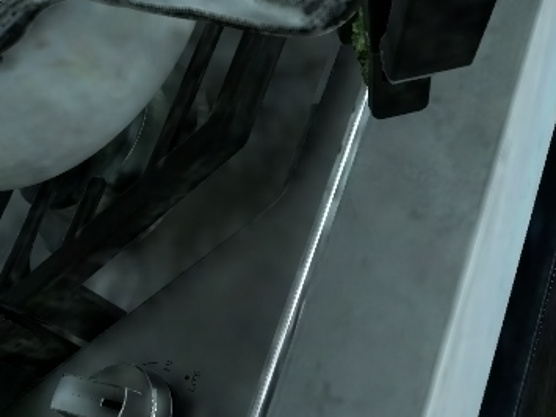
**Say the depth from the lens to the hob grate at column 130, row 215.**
I'd estimate 42.0 centimetres.

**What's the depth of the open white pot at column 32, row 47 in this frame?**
The open white pot at column 32, row 47 sits about 37.3 centimetres away.

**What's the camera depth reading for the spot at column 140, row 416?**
Close to 37.4 centimetres.

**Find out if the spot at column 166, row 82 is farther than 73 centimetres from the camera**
No.

